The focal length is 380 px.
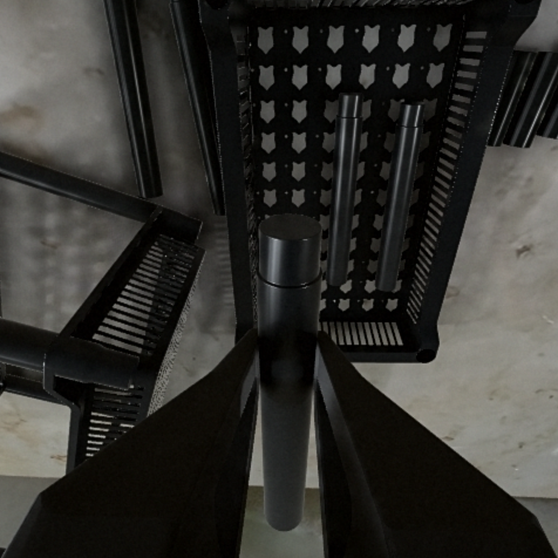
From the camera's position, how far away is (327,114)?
25.7 cm

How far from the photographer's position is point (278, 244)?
3.43 inches

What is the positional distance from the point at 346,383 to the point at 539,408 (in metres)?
0.442

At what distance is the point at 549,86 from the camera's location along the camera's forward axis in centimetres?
22.9

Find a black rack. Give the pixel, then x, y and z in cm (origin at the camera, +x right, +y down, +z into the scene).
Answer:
(97,359), at (-7.6, 3.6, 15.7)

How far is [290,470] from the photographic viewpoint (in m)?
0.133

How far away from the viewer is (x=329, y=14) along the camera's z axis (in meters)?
0.228

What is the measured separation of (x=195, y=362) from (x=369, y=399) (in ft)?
1.091

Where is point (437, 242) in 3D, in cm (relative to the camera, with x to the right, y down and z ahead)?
(11.4, -2.3, 27.1)

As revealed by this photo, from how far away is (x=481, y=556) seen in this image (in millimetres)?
39

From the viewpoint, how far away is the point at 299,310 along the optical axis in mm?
95

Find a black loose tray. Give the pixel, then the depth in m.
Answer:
(497, 0), 0.196 m

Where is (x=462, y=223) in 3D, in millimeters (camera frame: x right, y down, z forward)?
(126, -35, 260)

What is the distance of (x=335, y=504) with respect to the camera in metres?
0.088

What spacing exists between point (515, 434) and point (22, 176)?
542 mm

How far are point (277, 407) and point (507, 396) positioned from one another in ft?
1.254
